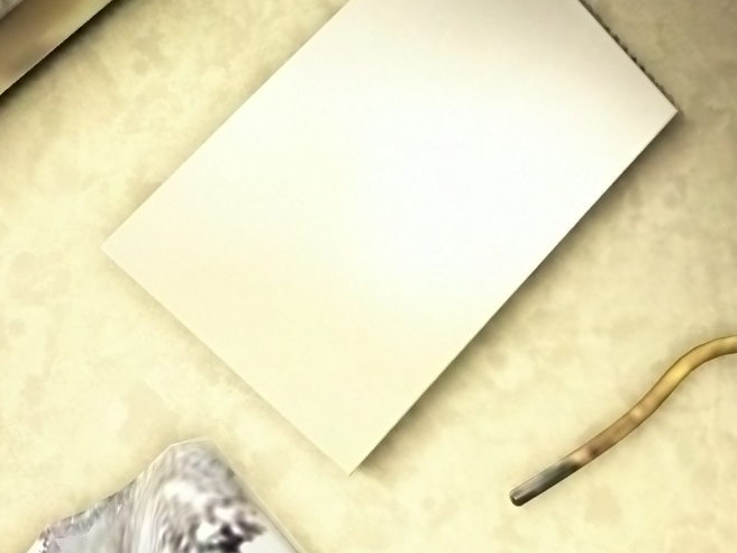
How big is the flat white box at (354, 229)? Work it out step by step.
Actual span ≈ 13.3 cm
Opposite edges: (223, 361), (581, 3)
Apparent span = √((581 − 223)² + (361 − 3)²) = 506 px
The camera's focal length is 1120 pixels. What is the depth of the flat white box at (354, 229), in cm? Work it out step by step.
Depth = focal length × actual span / apparent span = 1120 × 13.3 / 506 = 29.4 cm
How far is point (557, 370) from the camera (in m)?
0.310
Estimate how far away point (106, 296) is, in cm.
30.8
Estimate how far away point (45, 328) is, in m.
0.307
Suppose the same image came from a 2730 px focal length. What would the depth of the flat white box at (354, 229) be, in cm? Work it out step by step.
Depth = focal length × actual span / apparent span = 2730 × 13.3 / 506 = 71.8 cm
